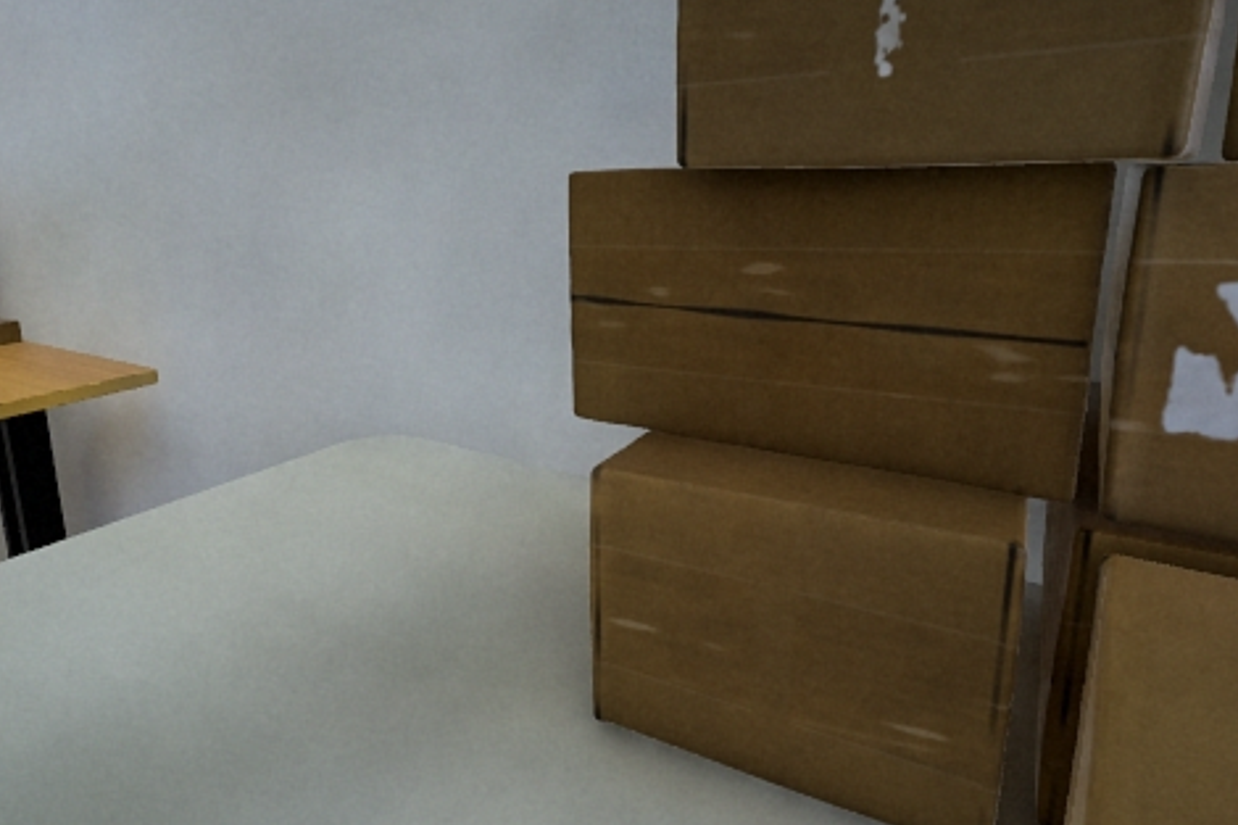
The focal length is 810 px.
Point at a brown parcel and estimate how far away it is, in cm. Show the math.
Position in the image: (846, 586)
Opposite edges: (590, 605), (1016, 678)
Apparent size = √((1016 - 590)² + (678 - 605)²) = 432 px
Real size ≈ 13.0 cm
Depth = focal length × real size / apparent size = 810 × 13.0 / 432 = 24.4 cm
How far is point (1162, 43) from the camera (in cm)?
18.0
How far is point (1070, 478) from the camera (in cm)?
23.5
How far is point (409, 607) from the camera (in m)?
0.383
